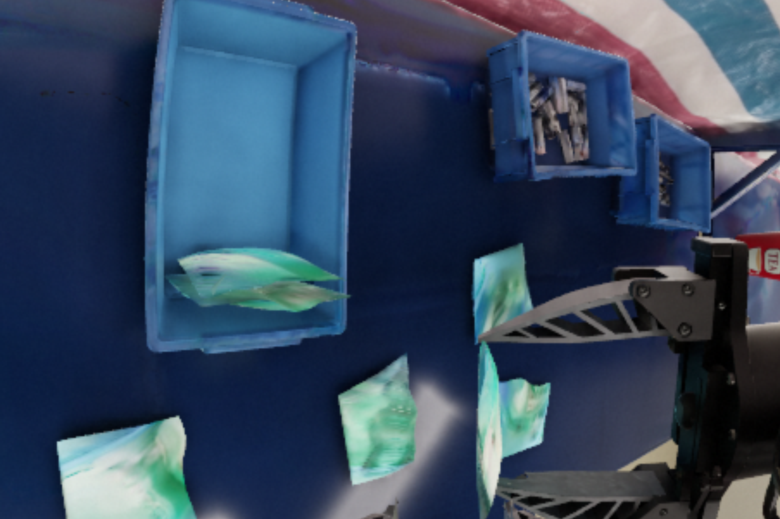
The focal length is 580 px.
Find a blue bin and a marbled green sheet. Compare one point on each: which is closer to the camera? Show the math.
Blue bin: at (587, 64), depth ≈ 43.2 cm
Marbled green sheet: at (485, 488), depth ≈ 19.5 cm
Comparison: 19.5 < 43.2
Closer: marbled green sheet
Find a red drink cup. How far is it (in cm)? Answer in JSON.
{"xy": [767, 252], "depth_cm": 75.8}
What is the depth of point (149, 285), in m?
0.202
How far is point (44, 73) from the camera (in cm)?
20.0
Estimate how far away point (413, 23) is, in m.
0.347
